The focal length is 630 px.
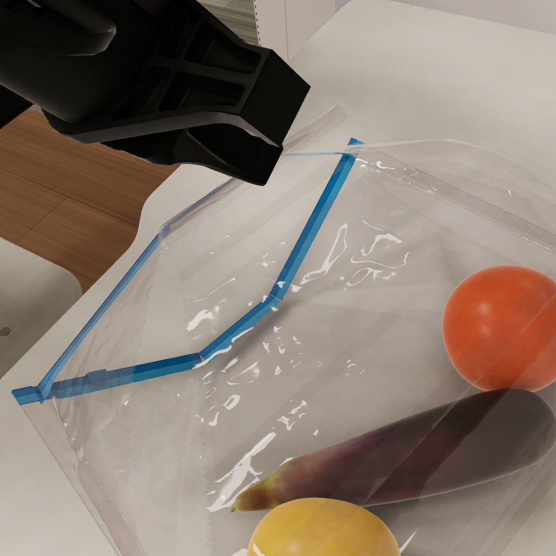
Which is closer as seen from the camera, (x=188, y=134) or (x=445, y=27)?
(x=188, y=134)

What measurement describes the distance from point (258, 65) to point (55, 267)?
663 millimetres

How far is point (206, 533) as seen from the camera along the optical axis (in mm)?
356

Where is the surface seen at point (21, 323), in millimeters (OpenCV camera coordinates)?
(-293, 52, 721)

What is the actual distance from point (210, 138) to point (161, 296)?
0.777ft

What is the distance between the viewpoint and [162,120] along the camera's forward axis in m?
0.19

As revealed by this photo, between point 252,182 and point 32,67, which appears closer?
point 32,67

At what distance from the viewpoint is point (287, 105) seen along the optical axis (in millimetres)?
176

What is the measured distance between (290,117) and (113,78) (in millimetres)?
61

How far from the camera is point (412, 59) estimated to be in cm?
64.3

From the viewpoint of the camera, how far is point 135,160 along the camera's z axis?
5.748 ft

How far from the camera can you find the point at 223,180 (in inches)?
21.56

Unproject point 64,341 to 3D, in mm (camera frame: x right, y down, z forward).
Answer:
(-152, 45, 450)

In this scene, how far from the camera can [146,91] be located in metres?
0.20

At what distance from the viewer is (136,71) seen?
200 millimetres

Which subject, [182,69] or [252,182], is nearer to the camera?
[182,69]

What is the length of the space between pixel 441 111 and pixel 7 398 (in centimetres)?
44.0

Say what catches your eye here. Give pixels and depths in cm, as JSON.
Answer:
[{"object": "clear zip bag", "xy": [371, 342], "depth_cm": 27.6}]
